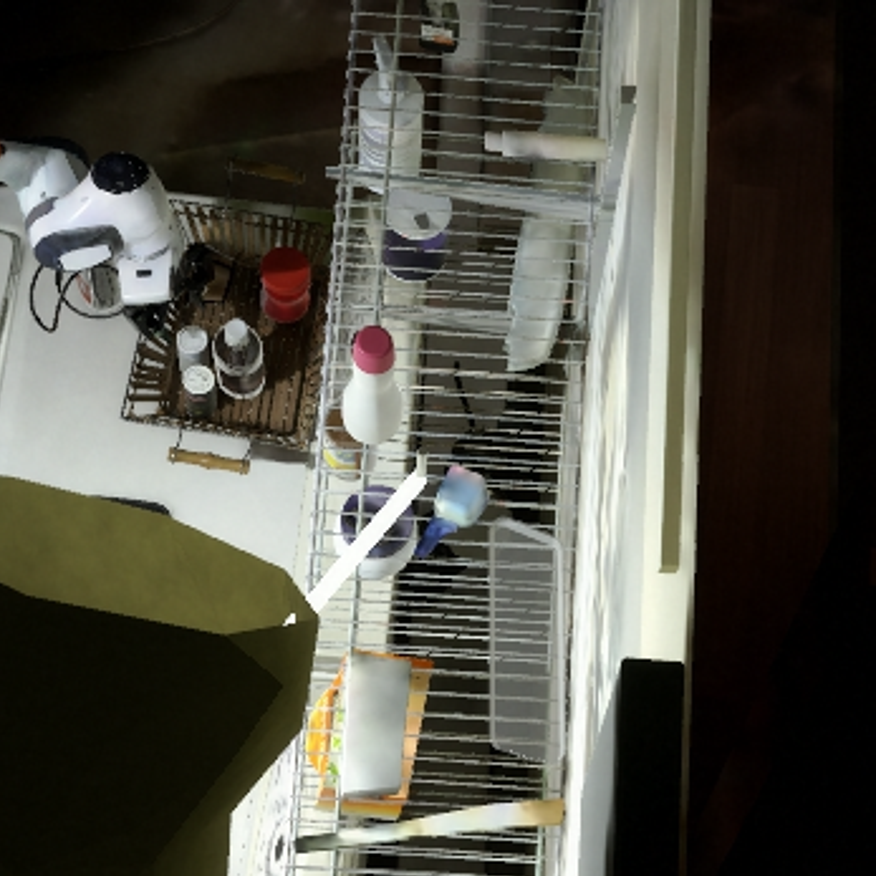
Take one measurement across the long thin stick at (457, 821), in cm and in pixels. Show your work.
True span: about 29.5 cm
Edges: (293, 840), (565, 809)
Span in pixels = sqrt((565 - 293)^2 + (840 - 809)^2) = 274 px
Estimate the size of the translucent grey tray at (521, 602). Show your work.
True span: about 26.7 cm
Edges: (525, 525), (529, 759)
Span in pixels = sqrt((529 - 525)^2 + (759 - 525)^2) = 234 px
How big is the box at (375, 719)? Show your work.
True span: about 15.6 cm
Edges: (369, 797), (380, 656)
Span in pixels = sqrt((380 - 369)^2 + (797 - 656)^2) = 141 px
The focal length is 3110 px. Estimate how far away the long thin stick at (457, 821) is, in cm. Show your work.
Depth = focal length * true span / span in pixels = 3110 * 29.5 / 274 = 334.8 cm
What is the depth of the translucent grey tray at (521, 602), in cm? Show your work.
Depth = focal length * true span / span in pixels = 3110 * 26.7 / 234 = 354.9 cm
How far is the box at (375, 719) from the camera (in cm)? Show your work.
Depth = focal length * true span / span in pixels = 3110 * 15.6 / 141 = 344.1 cm
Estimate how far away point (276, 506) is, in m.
4.20
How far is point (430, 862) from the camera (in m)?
4.94
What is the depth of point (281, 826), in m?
3.95
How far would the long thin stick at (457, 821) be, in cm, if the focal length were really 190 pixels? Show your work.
Depth = focal length * true span / span in pixels = 190 * 29.5 / 274 = 20.5 cm
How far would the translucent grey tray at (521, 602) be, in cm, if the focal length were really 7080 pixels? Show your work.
Depth = focal length * true span / span in pixels = 7080 * 26.7 / 234 = 807.8 cm
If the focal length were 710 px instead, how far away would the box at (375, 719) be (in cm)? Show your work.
Depth = focal length * true span / span in pixels = 710 * 15.6 / 141 = 78.6 cm
